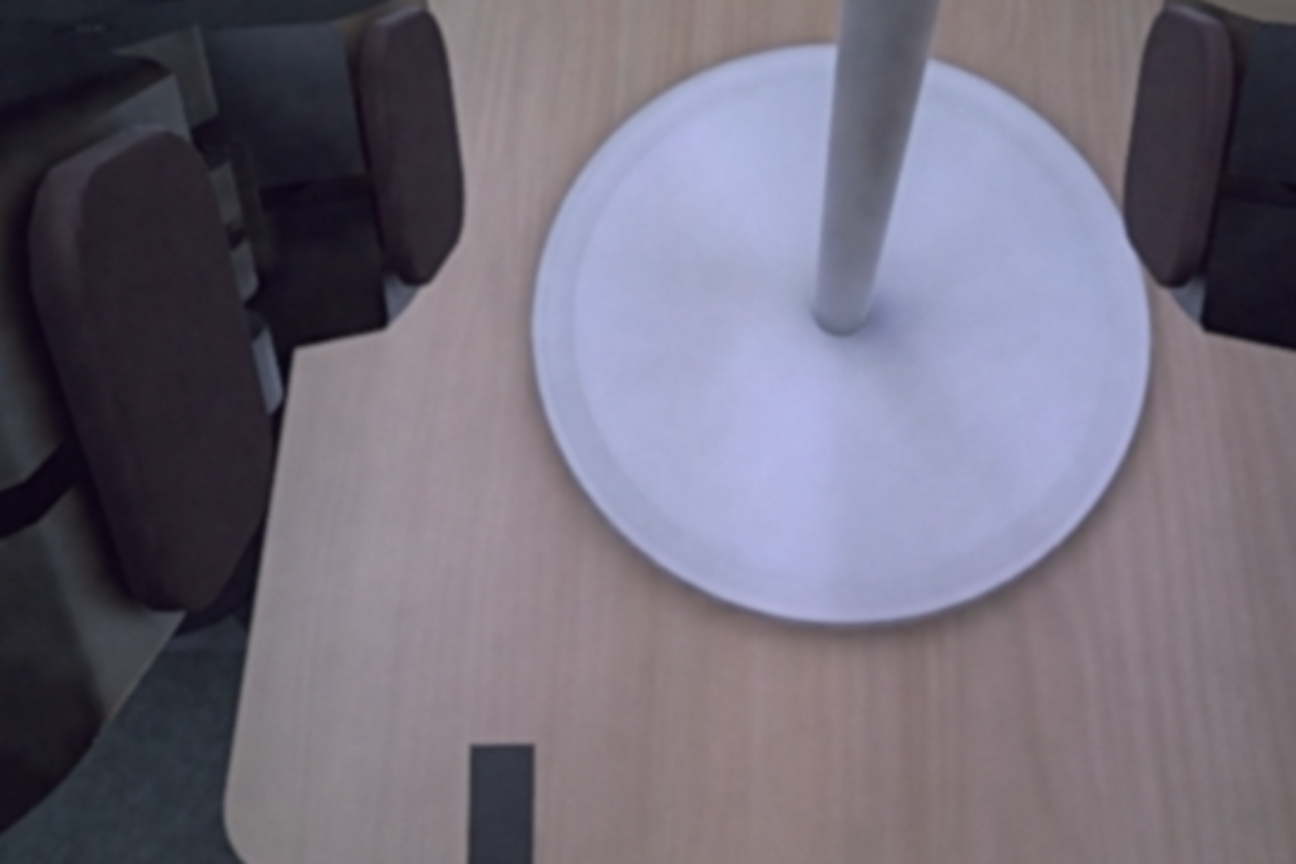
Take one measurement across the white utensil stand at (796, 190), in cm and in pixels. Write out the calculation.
Real size ≈ 18.6 cm
Opposite edges: (542, 251), (1054, 129)
Size in pixels = √((1054 - 542)² + (251 - 129)²) = 526 px
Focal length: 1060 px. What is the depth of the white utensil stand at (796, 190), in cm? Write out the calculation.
Depth = focal length · real size / size in pixels = 1060 · 18.6 / 526 = 37.5 cm
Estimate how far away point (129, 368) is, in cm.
6.2
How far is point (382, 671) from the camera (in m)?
0.337
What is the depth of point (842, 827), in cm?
32.4
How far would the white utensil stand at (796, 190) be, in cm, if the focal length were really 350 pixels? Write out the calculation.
Depth = focal length · real size / size in pixels = 350 · 18.6 / 526 = 12.4 cm
